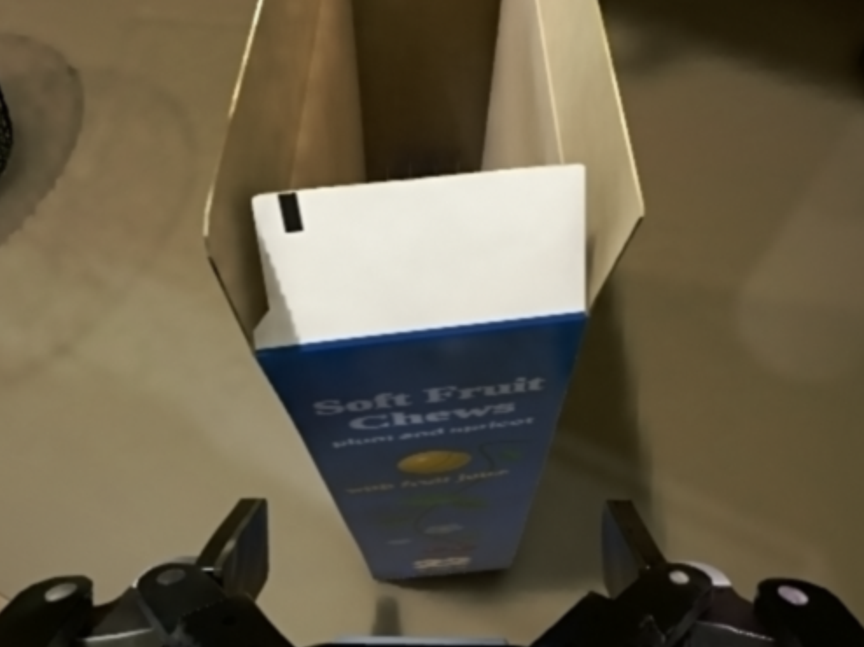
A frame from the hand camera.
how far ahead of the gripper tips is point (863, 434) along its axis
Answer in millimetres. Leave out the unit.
144

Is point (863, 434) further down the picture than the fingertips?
no

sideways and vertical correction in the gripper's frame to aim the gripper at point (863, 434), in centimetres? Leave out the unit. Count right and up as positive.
+19.8, -2.5

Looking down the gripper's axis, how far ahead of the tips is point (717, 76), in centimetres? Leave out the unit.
29.4

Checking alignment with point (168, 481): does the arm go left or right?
left

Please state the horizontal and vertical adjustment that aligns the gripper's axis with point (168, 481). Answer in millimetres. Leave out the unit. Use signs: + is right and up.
-122, -36

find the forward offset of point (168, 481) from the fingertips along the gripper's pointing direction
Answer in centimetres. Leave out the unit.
11.4

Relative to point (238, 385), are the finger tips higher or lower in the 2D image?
lower

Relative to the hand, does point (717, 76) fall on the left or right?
right

